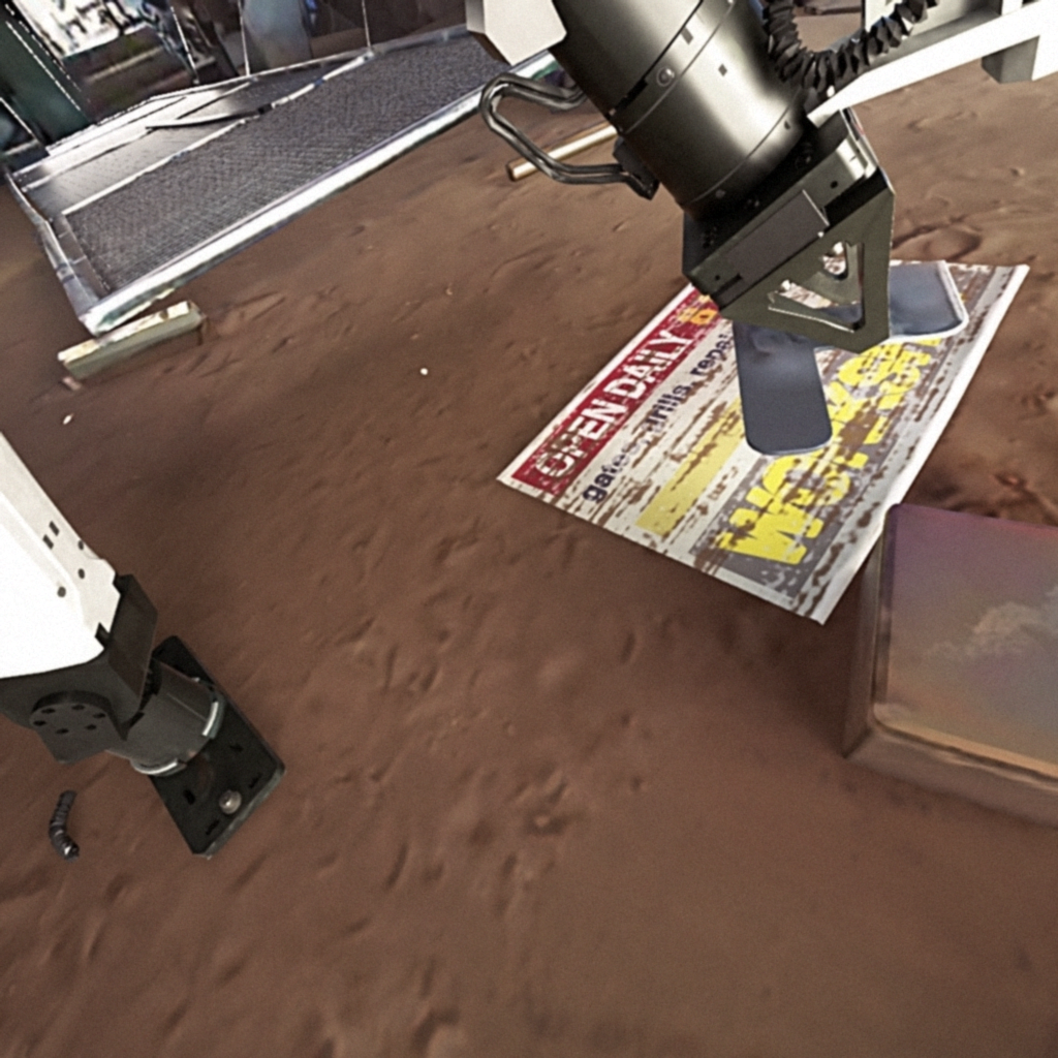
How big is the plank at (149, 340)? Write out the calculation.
Real size ~ 26.2 cm
Edges: (71, 372), (208, 317)
Size in pixels = sqrt((208 - 71)**2 + (372 - 317)**2) = 148 px
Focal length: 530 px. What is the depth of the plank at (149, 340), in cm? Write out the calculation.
Distance = focal length * real size / size in pixels = 530 * 26.2 / 148 = 93.8 cm
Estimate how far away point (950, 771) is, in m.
0.239
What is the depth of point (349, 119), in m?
1.501
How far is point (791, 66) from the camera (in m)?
0.170
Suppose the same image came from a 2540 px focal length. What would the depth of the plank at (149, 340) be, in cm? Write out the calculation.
Distance = focal length * real size / size in pixels = 2540 * 26.2 / 148 = 449.6 cm
